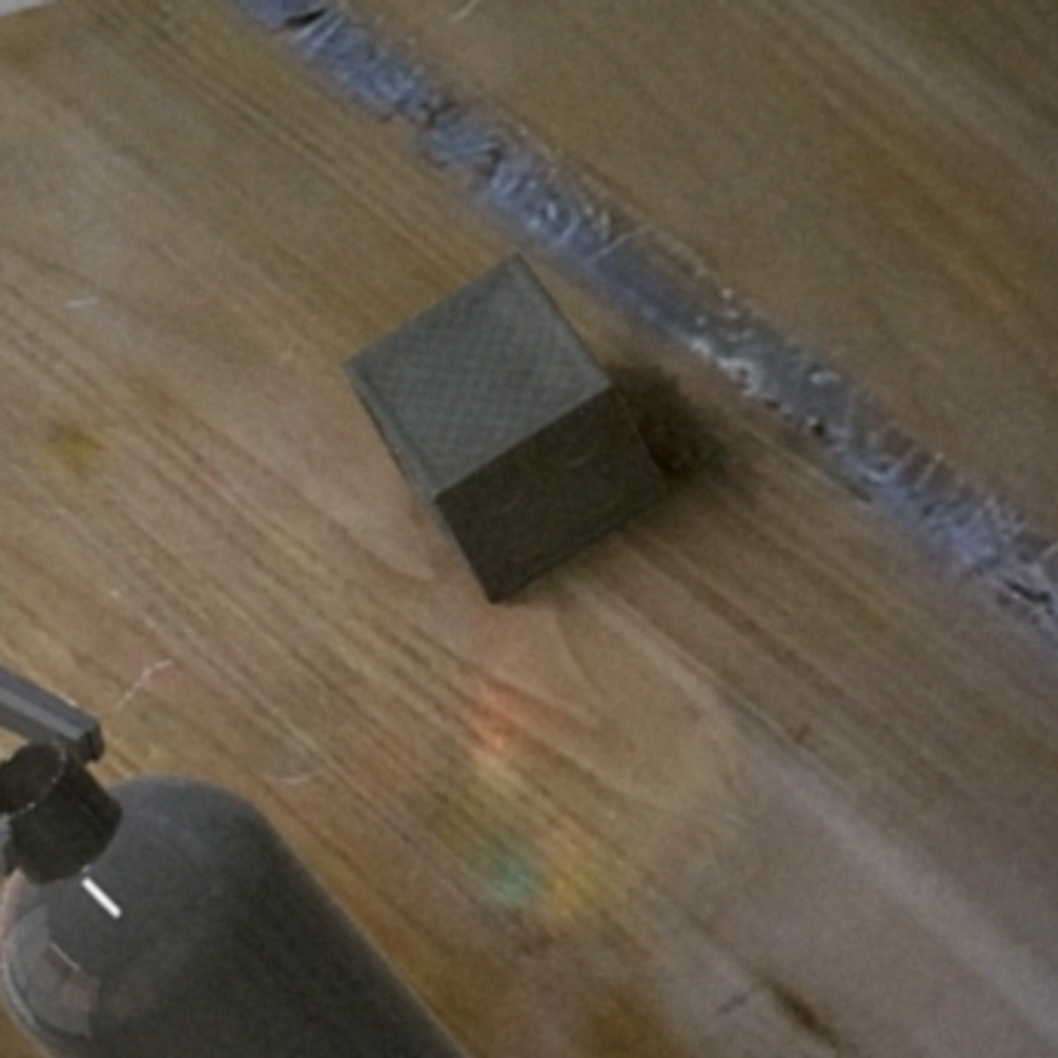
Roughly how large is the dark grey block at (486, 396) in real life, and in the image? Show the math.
Physical size ≈ 7.5 cm
Opposite edges: (429, 306), (583, 548)
Apparent size = √((583 - 429)² + (548 - 306)²) = 287 px
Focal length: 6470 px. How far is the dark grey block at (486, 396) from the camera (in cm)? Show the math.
Distance = focal length · physical size / apparent size = 6470 · 7.5 / 287 = 169.1 cm
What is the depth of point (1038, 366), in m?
1.676
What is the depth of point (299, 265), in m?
1.782
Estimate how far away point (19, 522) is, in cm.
177.0
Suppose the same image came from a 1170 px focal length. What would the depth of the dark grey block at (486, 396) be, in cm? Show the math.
Distance = focal length · physical size / apparent size = 1170 · 7.5 / 287 = 30.6 cm
